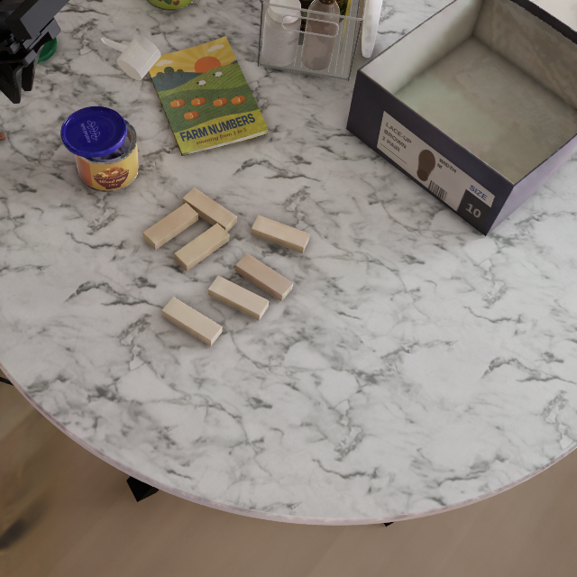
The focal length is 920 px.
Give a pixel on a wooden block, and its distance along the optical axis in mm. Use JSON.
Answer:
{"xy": [208, 238], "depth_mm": 1203}

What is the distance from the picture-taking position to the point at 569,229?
1287 millimetres

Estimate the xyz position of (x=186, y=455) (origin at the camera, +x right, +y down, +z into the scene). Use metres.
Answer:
(-0.119, 0.194, 1.060)

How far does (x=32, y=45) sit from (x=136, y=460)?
19.27 inches

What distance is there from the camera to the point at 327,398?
1.11 metres

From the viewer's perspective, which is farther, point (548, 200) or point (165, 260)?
point (548, 200)

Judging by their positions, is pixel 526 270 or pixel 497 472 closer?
pixel 497 472

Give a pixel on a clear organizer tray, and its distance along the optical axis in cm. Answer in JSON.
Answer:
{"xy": [279, 50], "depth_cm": 136.0}

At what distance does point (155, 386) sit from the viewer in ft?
3.62

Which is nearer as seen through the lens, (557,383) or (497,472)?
(497,472)

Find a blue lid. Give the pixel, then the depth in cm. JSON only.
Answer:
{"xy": [87, 135], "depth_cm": 121.0}

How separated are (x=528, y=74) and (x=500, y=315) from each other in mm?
447

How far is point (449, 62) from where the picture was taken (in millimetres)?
1433

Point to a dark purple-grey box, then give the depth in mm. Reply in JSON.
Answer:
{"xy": [510, 63], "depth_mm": 1445}

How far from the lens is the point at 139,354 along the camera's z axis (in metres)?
1.12

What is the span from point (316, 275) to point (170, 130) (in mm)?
313

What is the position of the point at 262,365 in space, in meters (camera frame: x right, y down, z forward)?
(-0.032, 0.095, 1.130)

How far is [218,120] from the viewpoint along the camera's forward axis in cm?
131.9

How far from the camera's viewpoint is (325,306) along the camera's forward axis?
118.3 centimetres

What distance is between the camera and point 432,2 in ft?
4.95

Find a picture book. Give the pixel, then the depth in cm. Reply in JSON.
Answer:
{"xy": [196, 90], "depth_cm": 134.5}

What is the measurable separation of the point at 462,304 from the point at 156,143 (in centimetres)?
48.2
